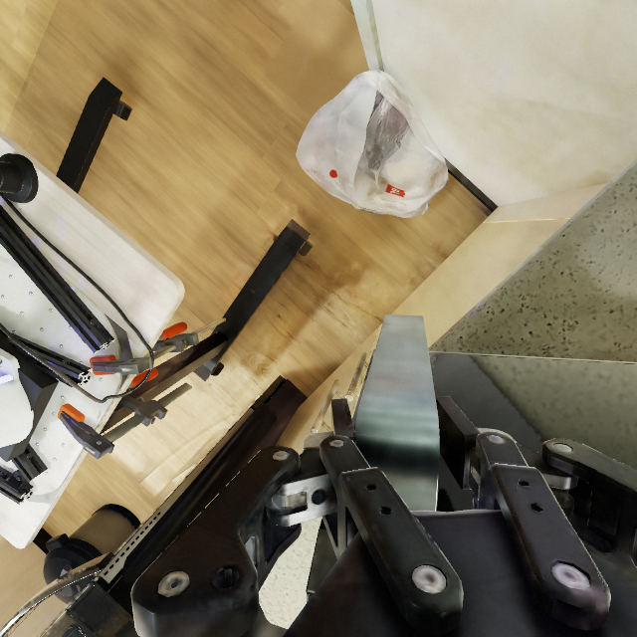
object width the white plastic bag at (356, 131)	14.6in
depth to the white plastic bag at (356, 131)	35.2in
